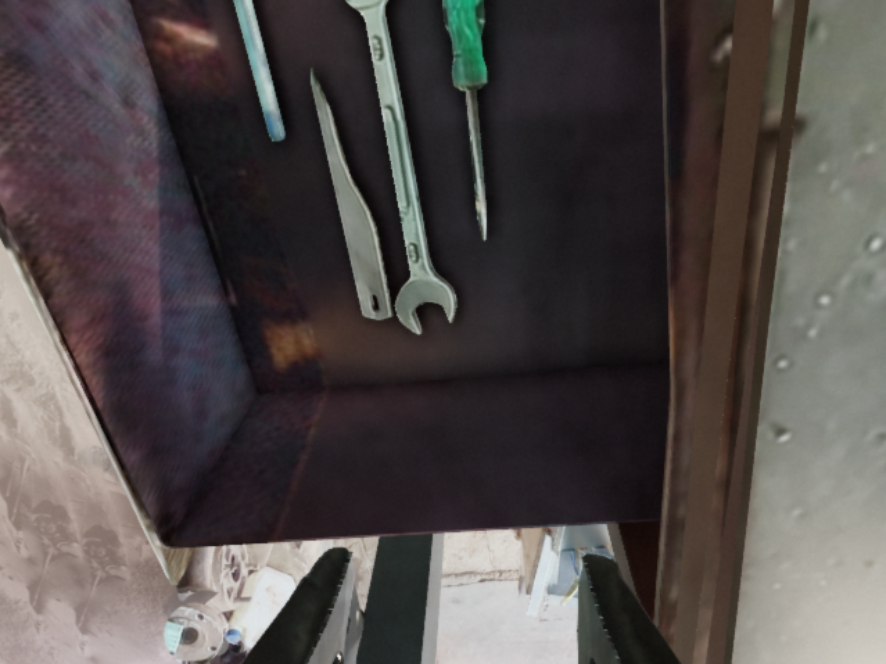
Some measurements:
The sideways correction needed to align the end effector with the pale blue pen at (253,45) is 111 mm to the left.
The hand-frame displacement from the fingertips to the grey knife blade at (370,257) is 60 mm to the left, 50 mm down and 244 mm forward.
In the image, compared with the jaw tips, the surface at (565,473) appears higher.
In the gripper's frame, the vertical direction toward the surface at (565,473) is down.
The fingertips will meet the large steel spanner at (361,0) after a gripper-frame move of 56 mm to the left, 82 mm up and 251 mm forward.
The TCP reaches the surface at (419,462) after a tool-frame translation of 29 mm to the left, 138 mm down and 171 mm forward.
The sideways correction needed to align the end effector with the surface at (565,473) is 47 mm to the right.
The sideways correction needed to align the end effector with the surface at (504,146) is 15 mm to the right.
